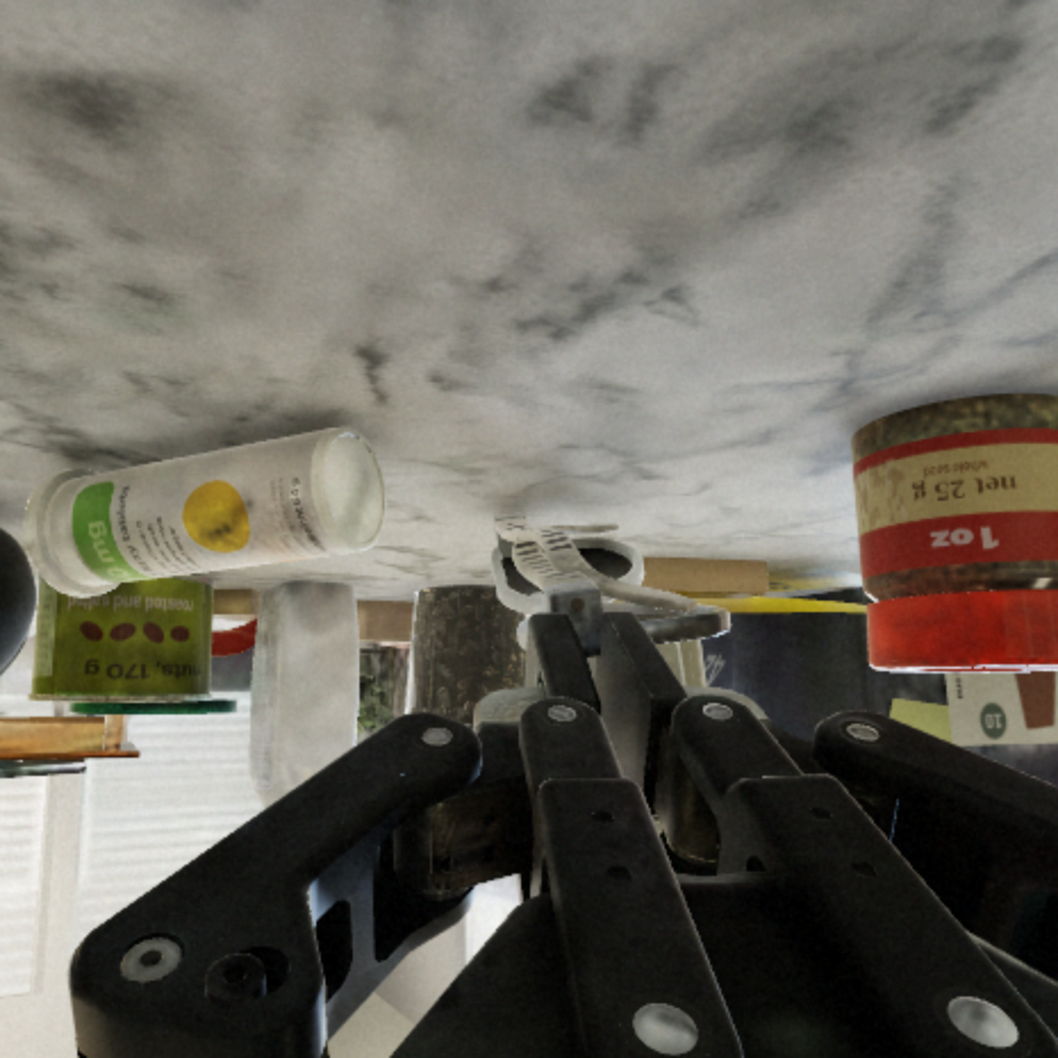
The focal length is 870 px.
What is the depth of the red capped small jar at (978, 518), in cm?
17.3
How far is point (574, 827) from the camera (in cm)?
9.2
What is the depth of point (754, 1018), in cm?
7.7
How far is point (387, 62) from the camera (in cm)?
8.4
